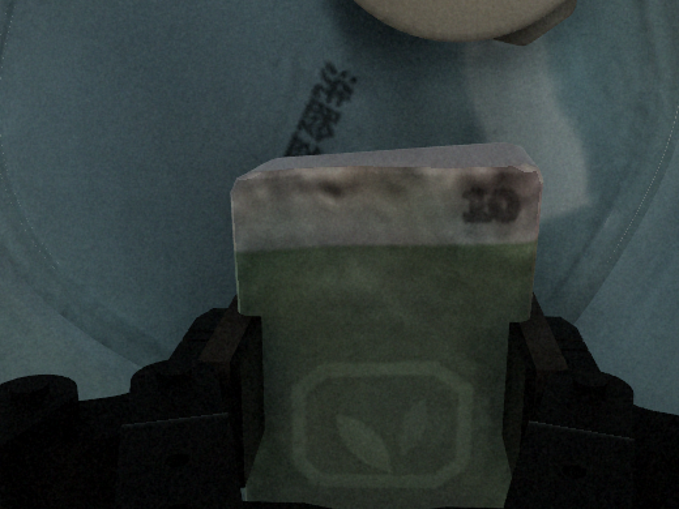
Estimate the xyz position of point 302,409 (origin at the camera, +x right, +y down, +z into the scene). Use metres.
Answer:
(-0.007, 0.028, 0.144)

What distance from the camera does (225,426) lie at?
3.63 inches

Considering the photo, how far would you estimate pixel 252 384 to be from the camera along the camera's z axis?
133 mm

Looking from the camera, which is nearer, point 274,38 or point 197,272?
point 274,38

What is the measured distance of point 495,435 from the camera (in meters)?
0.143

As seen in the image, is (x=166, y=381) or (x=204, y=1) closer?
(x=166, y=381)

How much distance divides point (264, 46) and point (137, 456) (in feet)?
0.391

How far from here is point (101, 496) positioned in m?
0.111

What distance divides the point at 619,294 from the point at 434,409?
7.6 centimetres

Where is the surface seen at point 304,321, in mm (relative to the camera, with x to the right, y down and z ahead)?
(-6, 12, 139)

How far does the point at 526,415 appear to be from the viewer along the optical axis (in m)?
0.121

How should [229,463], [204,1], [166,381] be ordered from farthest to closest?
[204,1], [166,381], [229,463]

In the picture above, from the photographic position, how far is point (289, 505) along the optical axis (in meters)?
0.089

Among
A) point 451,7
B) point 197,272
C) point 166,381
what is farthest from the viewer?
point 197,272

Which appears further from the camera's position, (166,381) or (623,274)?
(623,274)

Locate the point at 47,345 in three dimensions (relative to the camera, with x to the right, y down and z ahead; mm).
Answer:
(-74, 23, 209)

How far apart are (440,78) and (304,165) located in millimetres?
60

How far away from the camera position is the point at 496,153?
0.138 meters

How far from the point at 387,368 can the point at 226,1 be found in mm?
94

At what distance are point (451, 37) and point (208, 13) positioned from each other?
6.8cm

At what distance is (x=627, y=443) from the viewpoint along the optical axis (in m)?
0.088

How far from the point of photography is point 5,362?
0.199 meters

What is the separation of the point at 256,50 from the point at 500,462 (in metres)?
0.106
